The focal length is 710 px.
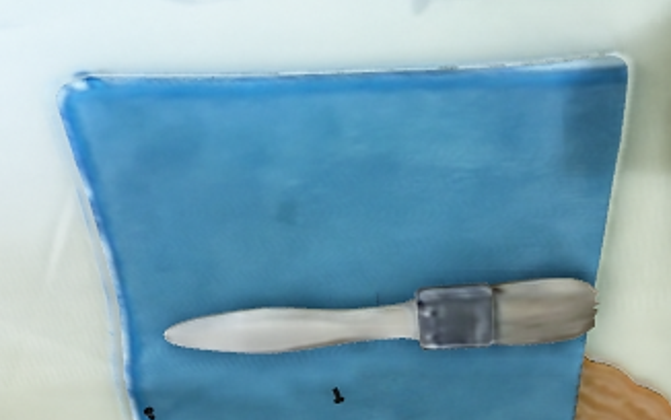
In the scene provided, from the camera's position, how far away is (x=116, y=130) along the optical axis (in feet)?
0.83

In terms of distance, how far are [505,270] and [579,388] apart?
6.2 centimetres

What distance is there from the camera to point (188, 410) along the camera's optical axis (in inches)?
11.65

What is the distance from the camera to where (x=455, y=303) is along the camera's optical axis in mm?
265

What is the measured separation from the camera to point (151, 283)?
27.4 centimetres

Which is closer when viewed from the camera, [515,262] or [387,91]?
[387,91]

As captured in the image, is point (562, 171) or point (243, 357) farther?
point (243, 357)

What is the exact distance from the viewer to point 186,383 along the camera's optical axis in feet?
0.95

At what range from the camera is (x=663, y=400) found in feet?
0.96

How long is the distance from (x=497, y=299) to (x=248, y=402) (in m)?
0.11

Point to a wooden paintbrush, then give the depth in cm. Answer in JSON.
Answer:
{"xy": [538, 299], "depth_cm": 26.4}

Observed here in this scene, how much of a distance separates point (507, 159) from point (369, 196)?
0.05 metres

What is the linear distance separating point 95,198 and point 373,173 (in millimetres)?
104

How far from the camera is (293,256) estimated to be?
0.883ft

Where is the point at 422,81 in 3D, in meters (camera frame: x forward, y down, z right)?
(0.245, -0.043, 0.028)

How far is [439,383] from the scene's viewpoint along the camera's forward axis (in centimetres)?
28.7

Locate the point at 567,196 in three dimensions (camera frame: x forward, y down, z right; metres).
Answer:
(0.259, -0.004, 0.080)

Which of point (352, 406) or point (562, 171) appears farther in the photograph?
point (352, 406)
